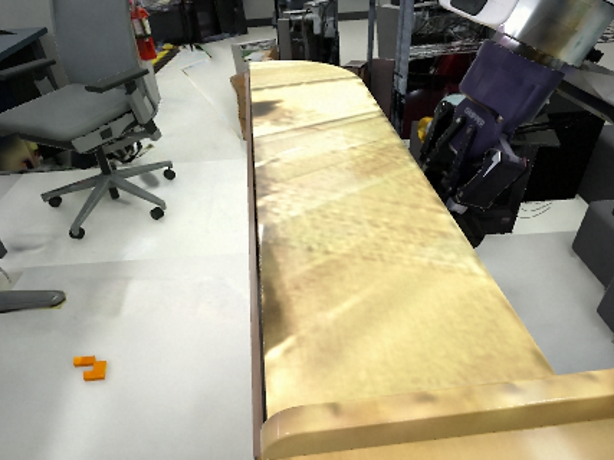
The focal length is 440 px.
Which sits closer to the camera, the orange zigzag block at (98, 368) or pixel (493, 118), in this frame? -> pixel (493, 118)
Compare the depth of the desk chair at (91, 33) and pixel (102, 315); which is closer to the camera? -> pixel (102, 315)
Let me know the depth of pixel (565, 196). Measure in m. Number only. -> 2.06
What distance separates pixel (498, 101) from the camera? Measure in m. Number only. -> 0.38
Based on this photo, what's the distance between the desk chair at (91, 33) and the orange zigzag block at (98, 368)? Measure in m. Number only. -> 1.41
What depth does the camera see pixel (141, 324) at? Measure in m. Number only. -> 1.56
From the camera, how far is pixel (591, 128)? Measure in m. Number only. -> 1.86
